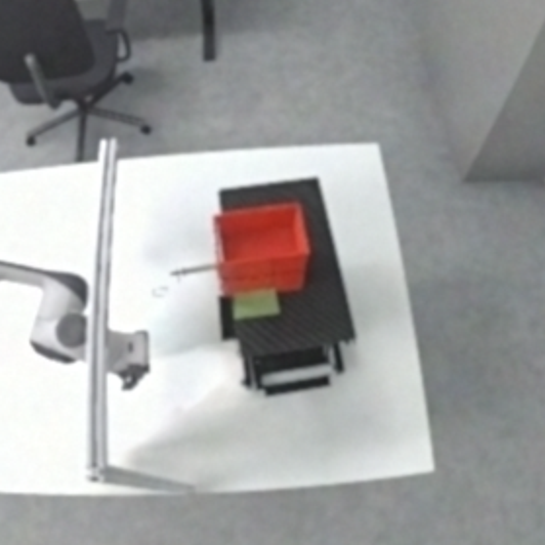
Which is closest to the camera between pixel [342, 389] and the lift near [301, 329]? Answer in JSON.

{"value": "lift near [301, 329]"}

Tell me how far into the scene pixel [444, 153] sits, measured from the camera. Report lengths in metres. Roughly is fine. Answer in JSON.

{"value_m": 2.5}

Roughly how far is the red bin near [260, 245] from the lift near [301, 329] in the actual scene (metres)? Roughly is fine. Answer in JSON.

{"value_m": 0.2}

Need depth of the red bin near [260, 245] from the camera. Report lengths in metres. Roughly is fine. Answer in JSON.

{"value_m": 1.1}

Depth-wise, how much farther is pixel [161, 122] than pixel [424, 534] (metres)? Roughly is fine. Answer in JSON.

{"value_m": 0.7}

